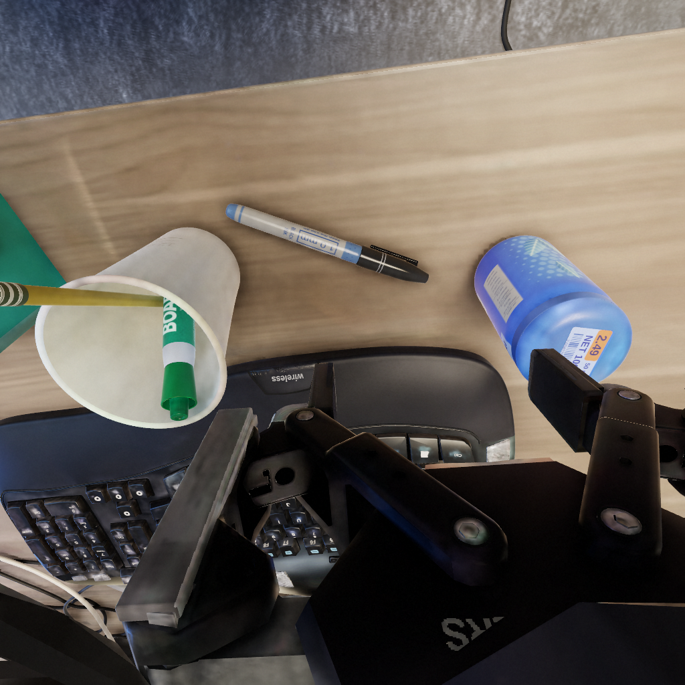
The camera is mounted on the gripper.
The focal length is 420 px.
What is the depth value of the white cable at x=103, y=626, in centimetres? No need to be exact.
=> 54cm
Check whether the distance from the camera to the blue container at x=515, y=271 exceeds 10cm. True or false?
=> True
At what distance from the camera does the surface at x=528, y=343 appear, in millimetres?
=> 207mm
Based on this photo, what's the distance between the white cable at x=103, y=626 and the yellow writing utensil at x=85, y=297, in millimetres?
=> 565mm
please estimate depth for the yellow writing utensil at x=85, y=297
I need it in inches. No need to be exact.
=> 7in
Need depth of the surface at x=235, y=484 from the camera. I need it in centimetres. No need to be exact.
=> 10cm
